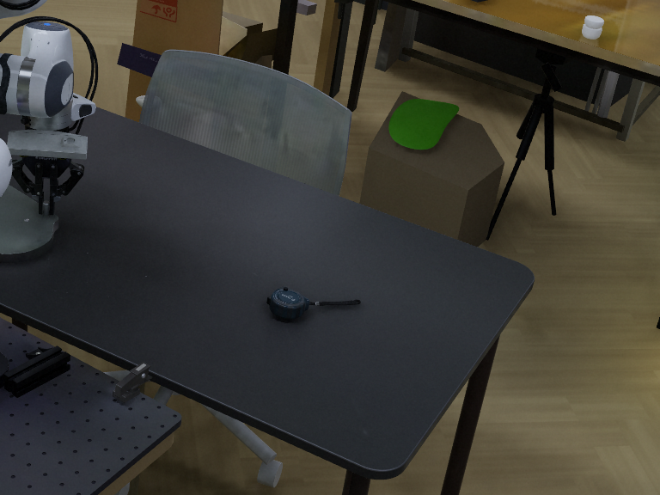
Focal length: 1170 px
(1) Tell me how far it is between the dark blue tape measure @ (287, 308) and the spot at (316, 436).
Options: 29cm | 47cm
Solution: 29cm
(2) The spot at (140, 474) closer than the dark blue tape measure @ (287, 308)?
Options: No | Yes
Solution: No
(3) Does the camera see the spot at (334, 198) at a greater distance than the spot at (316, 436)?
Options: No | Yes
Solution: Yes
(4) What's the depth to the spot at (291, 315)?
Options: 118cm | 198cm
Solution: 198cm
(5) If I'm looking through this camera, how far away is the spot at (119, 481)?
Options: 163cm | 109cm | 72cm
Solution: 163cm
